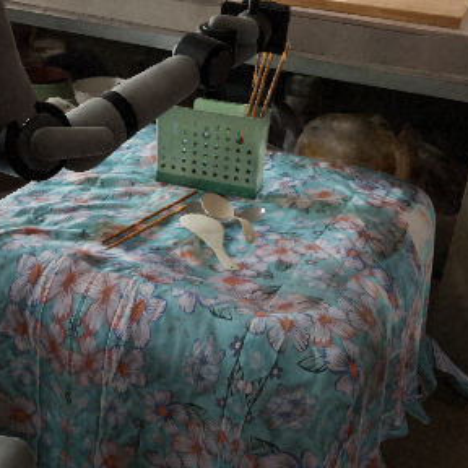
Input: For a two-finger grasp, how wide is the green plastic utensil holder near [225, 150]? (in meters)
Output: 0.19
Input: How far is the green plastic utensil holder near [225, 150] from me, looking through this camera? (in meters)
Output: 1.28
